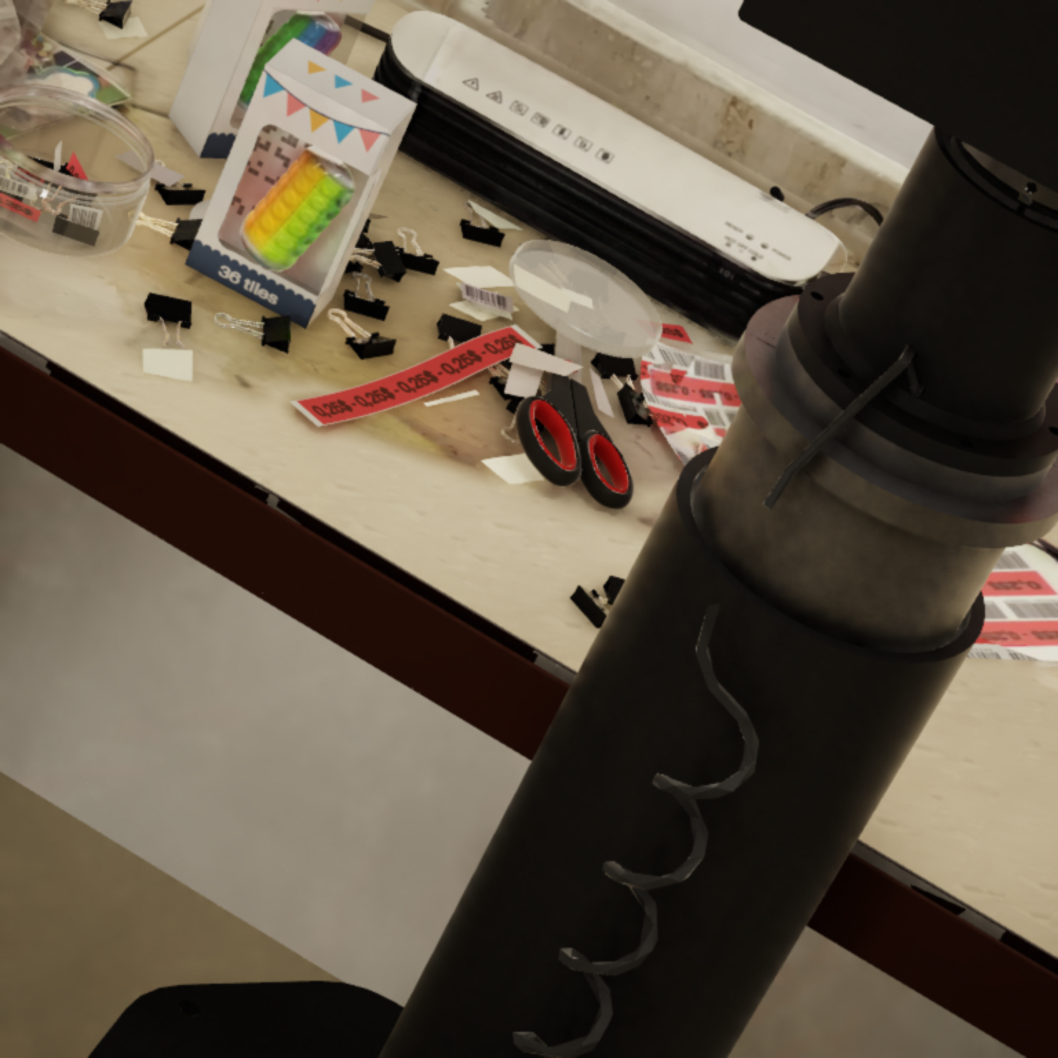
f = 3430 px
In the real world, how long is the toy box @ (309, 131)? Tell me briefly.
close to 0.5 ft
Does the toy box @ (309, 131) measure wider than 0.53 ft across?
No
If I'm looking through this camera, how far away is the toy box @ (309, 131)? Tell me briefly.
Somewhere near 6.2 ft.
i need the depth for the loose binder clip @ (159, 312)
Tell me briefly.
6.3 ft, roughly.
